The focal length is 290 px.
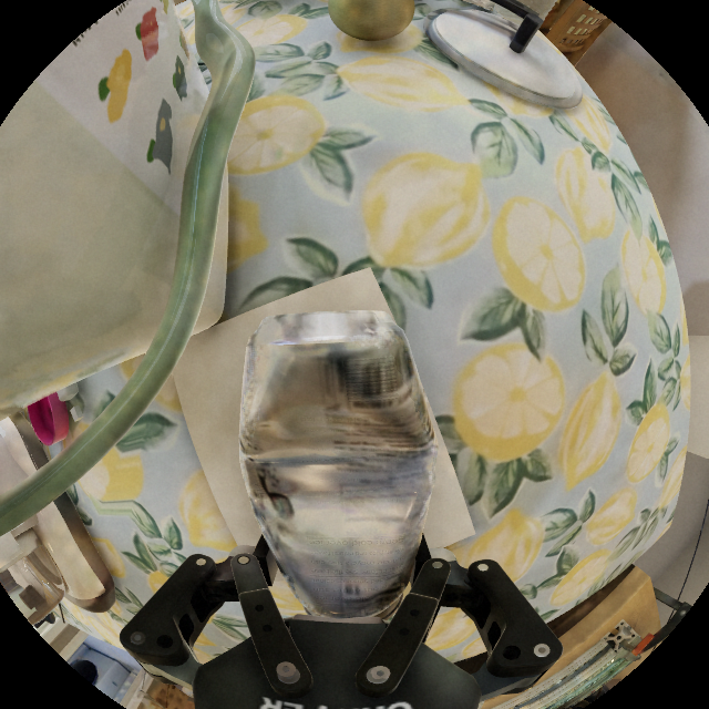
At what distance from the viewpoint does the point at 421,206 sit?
0.483 feet

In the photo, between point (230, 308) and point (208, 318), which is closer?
point (208, 318)

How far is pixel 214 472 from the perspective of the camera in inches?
5.92

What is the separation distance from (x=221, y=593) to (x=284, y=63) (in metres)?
0.330

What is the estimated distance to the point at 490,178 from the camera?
5.73 inches

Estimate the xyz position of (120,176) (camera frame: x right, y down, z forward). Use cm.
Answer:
(-6.0, -4.5, 4.7)

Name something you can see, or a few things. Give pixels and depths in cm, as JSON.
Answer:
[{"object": "round pot lid", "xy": [497, 64], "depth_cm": 12.7}, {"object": "shiny container", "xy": [332, 413], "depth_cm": 9.4}]

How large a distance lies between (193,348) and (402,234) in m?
0.134

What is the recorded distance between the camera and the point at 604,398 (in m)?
0.154

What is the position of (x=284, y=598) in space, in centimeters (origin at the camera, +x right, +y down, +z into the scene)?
(-5.4, 18.8, 16.4)

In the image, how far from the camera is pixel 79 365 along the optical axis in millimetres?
53

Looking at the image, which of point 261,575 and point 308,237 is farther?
point 308,237

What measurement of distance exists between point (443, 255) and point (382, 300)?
0.044 metres

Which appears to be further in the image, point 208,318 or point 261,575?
point 208,318

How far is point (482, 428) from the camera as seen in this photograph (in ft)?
0.508

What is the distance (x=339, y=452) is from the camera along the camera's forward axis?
0.346 ft

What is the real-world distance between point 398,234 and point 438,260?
26 mm

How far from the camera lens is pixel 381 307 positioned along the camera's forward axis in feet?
0.487
